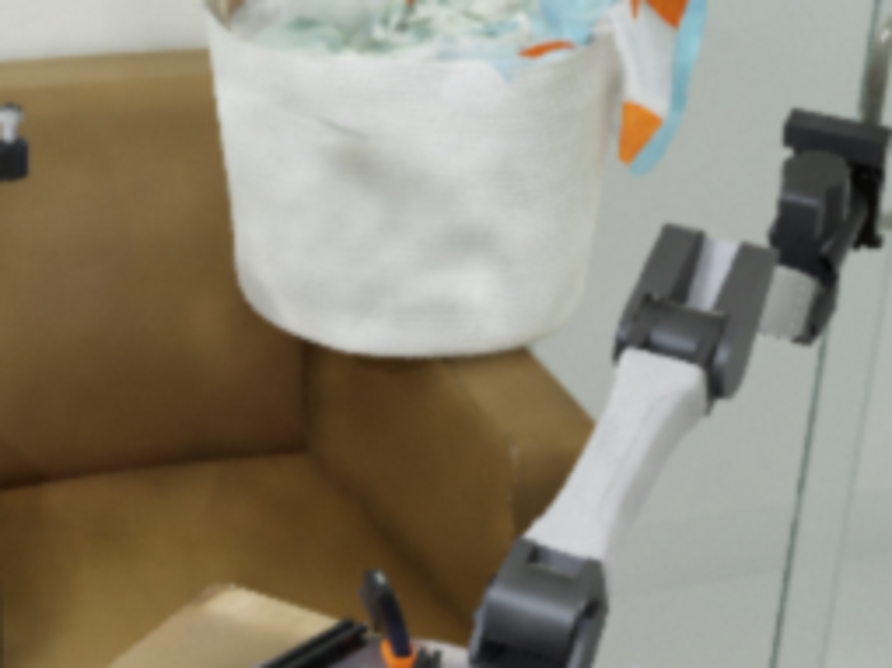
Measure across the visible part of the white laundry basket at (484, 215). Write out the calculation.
Actual size ≈ 39.0 cm
Edge pixels: (224, 140), (597, 205)
Size in pixels = √((597 − 224)² + (205 − 140)²) = 379 px
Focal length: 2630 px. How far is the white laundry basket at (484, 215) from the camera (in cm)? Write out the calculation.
Distance = focal length × actual size ÷ size in pixels = 2630 × 39.0 ÷ 379 = 270.6 cm
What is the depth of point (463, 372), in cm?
268.1
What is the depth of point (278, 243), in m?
2.724
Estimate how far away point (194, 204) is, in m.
2.965
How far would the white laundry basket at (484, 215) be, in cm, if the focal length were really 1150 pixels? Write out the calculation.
Distance = focal length × actual size ÷ size in pixels = 1150 × 39.0 ÷ 379 = 118.3 cm
